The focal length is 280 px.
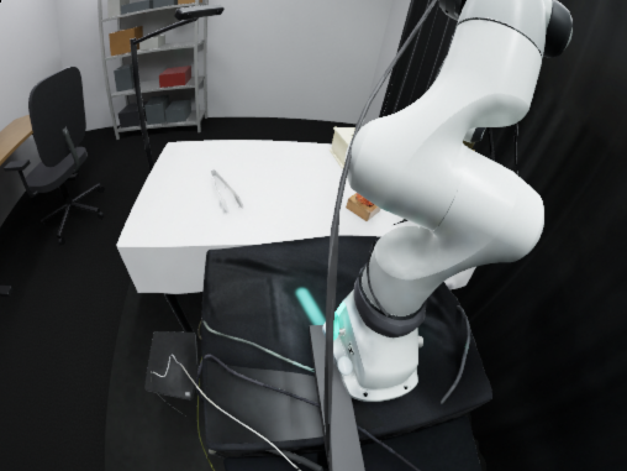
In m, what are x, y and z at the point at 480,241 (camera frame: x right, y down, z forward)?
(0.174, 0.004, 0.257)

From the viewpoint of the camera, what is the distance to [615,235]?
498mm

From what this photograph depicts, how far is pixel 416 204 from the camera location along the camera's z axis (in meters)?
0.270

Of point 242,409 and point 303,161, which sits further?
point 303,161

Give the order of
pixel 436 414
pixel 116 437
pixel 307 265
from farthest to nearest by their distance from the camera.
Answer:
pixel 116 437, pixel 307 265, pixel 436 414

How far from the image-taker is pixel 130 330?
117.9 centimetres

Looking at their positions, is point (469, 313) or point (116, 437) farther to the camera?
point (469, 313)

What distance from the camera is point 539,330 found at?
77.4cm

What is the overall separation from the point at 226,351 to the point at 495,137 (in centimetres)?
134.2

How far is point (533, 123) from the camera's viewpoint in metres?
0.825

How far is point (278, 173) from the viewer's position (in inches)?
38.29

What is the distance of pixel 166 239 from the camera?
69.7 cm

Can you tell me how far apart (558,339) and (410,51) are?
2.063m

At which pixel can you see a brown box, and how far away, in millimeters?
(365, 215), 840 millimeters

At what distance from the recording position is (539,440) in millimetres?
627

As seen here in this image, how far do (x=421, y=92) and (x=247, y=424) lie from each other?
1.998 meters

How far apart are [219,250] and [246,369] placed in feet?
0.932

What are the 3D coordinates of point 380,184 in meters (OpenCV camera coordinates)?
(0.068, -0.052, 0.277)
